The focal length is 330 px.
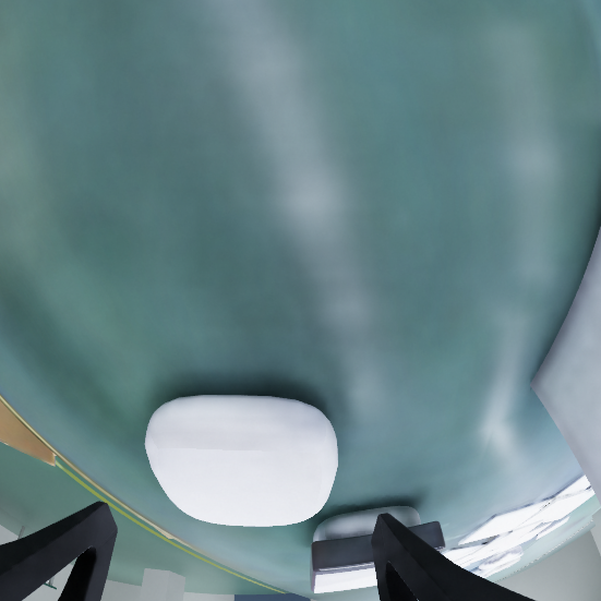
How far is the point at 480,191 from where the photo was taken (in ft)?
0.230

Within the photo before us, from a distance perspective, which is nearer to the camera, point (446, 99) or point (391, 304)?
point (446, 99)

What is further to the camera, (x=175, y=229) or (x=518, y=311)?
(x=518, y=311)

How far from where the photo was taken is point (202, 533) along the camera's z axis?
174 millimetres

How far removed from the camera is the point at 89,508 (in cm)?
6.5

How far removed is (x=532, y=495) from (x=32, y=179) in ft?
1.256

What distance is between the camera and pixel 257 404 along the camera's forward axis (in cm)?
9.0

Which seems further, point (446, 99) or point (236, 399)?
point (236, 399)

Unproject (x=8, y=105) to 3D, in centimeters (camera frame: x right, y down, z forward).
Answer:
(-7.0, -4.9, 4.6)

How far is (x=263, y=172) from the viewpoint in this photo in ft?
0.214

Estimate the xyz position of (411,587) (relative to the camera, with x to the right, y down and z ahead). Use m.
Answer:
(0.027, 0.064, 0.051)

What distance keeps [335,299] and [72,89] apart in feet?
0.269

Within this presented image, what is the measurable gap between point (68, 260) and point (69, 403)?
64mm

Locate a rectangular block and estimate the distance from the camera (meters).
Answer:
(365, 578), 0.143 meters

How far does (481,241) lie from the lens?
7.7cm

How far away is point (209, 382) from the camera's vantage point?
0.096 metres

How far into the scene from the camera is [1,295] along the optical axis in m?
0.073

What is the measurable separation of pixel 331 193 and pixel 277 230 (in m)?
0.015

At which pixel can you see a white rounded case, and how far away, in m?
(192,458), 0.085 m
